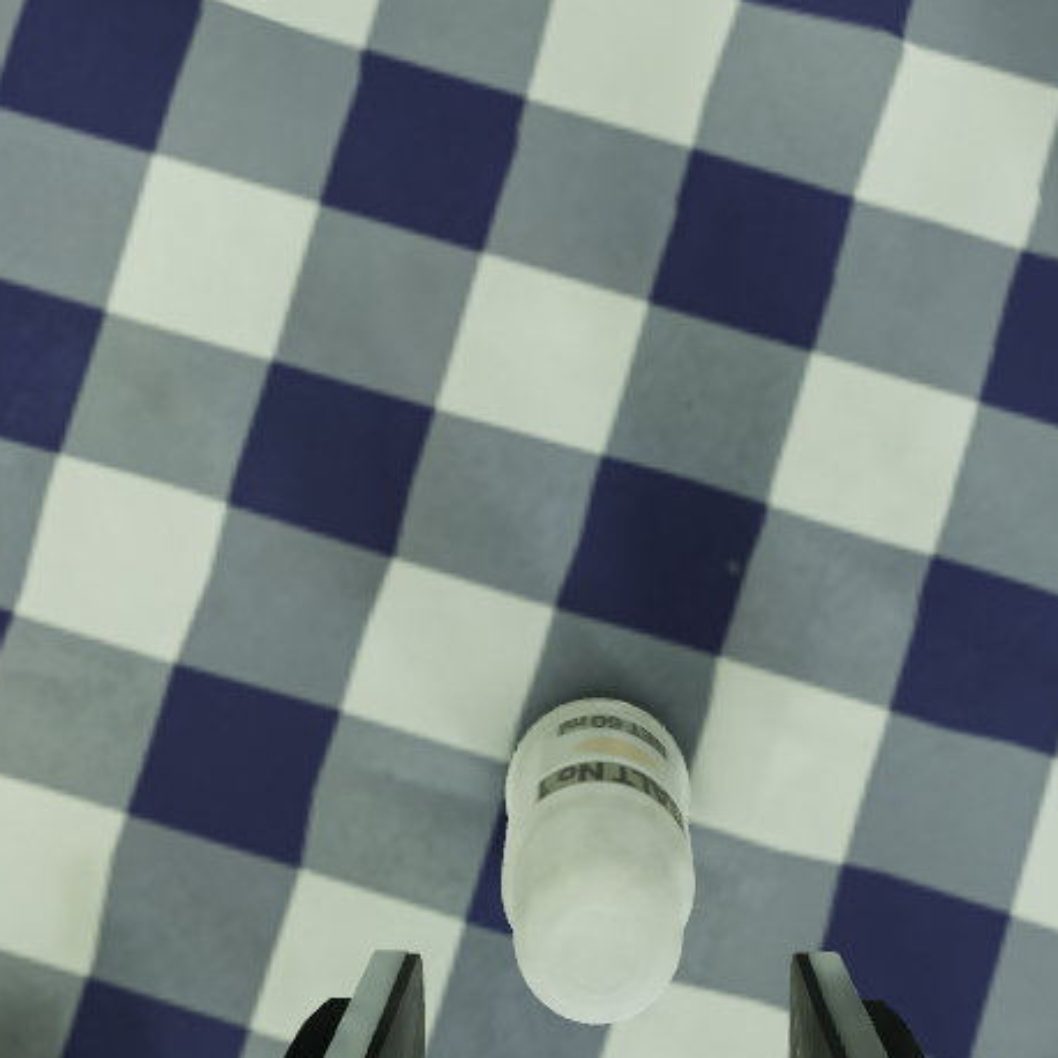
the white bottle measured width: 3.6 centimetres
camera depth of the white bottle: 14.2 centimetres
